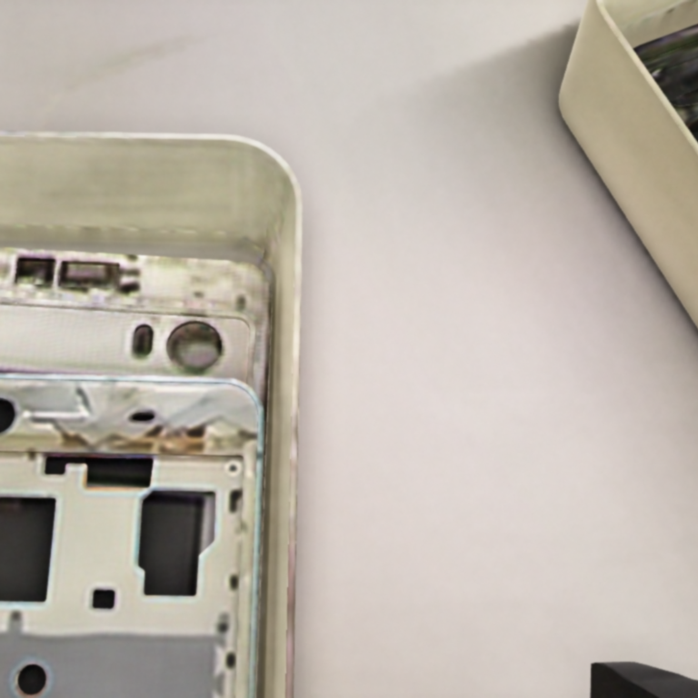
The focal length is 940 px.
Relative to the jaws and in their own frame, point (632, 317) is 7.6 centimeters to the right, 4.3 centimeters up and 9.2 centimeters forward.
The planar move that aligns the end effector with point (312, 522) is 0.7 centimeters to the right and 0.4 centimeters up.
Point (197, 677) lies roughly 4.5 centimeters from the fingertips.
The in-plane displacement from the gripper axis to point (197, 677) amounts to 1.3 centimeters to the left and 1.2 centimeters down.
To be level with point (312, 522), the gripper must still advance 7.3 centimeters.
